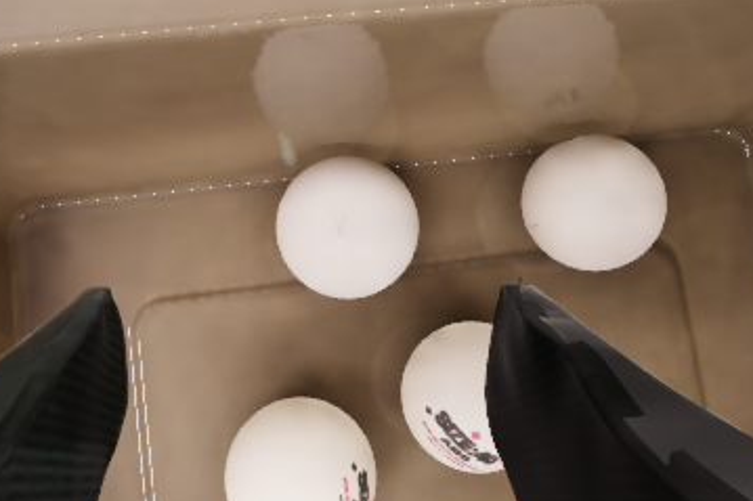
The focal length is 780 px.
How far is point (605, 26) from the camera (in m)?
0.179
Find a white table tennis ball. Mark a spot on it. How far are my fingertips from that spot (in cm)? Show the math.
Where the fingertips would meet: pixel (317, 332), depth ~ 11.9 cm
White table tennis ball: pixel (355, 246), depth ~ 20.1 cm
Forward = object depth - fingertip depth = 20.1 - 11.9 = 8.2 cm
Right of the fingertips ~ 1.1 cm
Down from the fingertips ~ -0.5 cm
Straight-line distance = sqrt(forward**2 + right**2 + down**2) = sqrt(8.2**2 + 1.1**2 + (-0.5)**2) = 8.3 cm
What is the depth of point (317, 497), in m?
0.189
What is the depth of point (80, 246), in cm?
23.1
